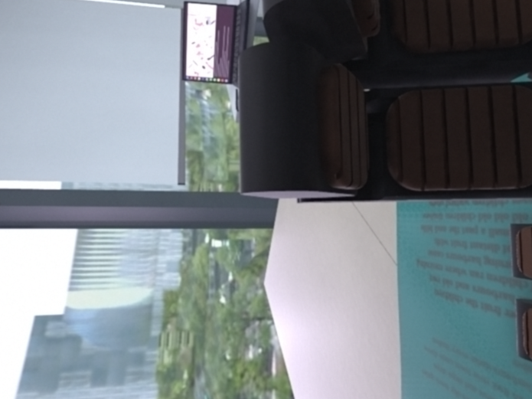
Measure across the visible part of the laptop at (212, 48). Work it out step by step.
Real size: about 27.0 cm
Opposite edges: (210, 82), (216, 3)
Apparent size = sqrt((216 - 210)^2 + (82 - 3)^2) = 79 px
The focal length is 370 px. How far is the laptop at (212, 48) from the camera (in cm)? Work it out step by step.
Depth = focal length * real size / apparent size = 370 * 27.0 / 79 = 126.5 cm
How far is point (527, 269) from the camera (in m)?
0.125
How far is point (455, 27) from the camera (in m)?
0.062
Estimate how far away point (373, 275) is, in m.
0.366
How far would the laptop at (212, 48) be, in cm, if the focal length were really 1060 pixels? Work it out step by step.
Depth = focal length * real size / apparent size = 1060 * 27.0 / 79 = 362.3 cm
